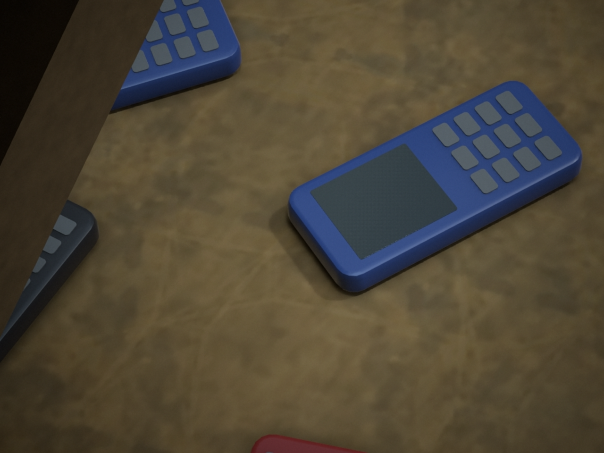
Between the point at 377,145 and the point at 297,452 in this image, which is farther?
the point at 377,145

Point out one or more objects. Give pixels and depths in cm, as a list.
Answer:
- phone (485,151): 74.1 cm

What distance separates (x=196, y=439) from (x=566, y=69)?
0.736 ft

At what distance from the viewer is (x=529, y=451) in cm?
68.1

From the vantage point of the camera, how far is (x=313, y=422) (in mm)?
692

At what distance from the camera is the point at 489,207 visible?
728 millimetres

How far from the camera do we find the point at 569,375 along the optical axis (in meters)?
0.699

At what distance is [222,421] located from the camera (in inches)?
27.32

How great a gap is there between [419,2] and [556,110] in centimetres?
8.1

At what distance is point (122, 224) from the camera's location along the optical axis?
2.451ft

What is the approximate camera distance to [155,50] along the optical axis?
779mm

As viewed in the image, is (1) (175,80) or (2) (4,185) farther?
(1) (175,80)

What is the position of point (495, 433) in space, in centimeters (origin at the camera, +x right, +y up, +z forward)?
(7.0, -7.5, 68.6)

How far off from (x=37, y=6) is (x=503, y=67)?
21.56 inches

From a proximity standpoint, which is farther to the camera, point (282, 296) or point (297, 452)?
point (282, 296)

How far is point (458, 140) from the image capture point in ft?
2.446

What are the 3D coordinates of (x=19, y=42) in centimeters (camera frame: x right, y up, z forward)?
(-3.8, 2.4, 25.2)

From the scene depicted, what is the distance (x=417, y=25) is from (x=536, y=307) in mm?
147
